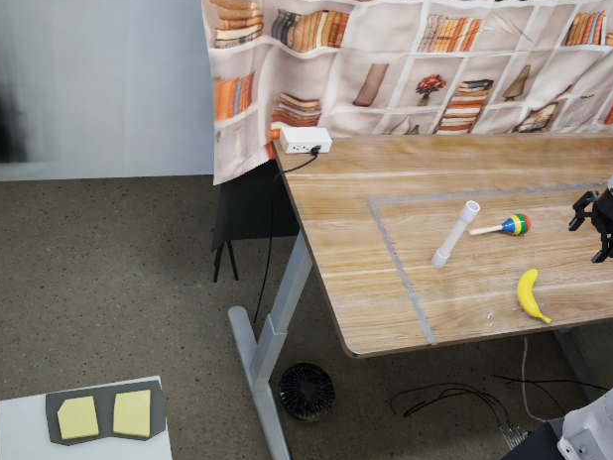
The range from the camera to the colorful maraca at (519, 225) is 1.79m.
Looking through the camera, the white pipe at (455, 231) is about 1.57m away.
The yellow toy banana at (524, 288) lies at roughly 1.64m from the camera.
Along the camera's viewing axis, the dark grey panel at (92, 406) is 1.74m out.
Comparing pixel (67, 134) with pixel (304, 180), the object at greater depth is pixel (67, 134).
The picture puts the floor fan at (308, 405) at a depth of 2.22m.
